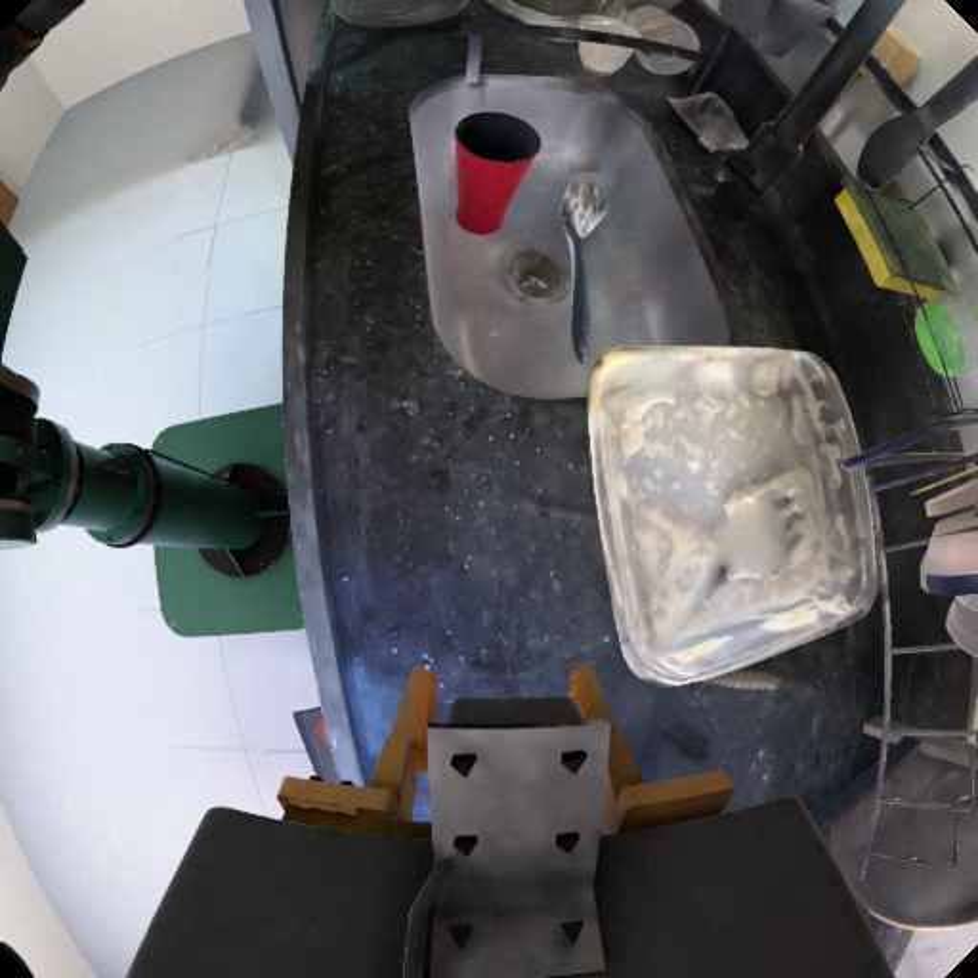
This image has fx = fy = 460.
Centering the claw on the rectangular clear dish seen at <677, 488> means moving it 5 inches to the right and 1 inch up.
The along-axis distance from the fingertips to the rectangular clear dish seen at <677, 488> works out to 7 inches.
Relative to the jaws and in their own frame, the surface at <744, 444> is 8 inches to the right, 2 inches up and 8 inches forward.
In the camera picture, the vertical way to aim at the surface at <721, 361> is up.
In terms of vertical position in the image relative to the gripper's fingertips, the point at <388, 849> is further down.
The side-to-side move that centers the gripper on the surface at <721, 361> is 6 inches to the right.
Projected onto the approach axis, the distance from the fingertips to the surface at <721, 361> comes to 8 inches.
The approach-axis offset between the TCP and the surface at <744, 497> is 7 inches.
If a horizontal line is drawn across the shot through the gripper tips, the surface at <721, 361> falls above it.
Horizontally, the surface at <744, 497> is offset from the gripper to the right.
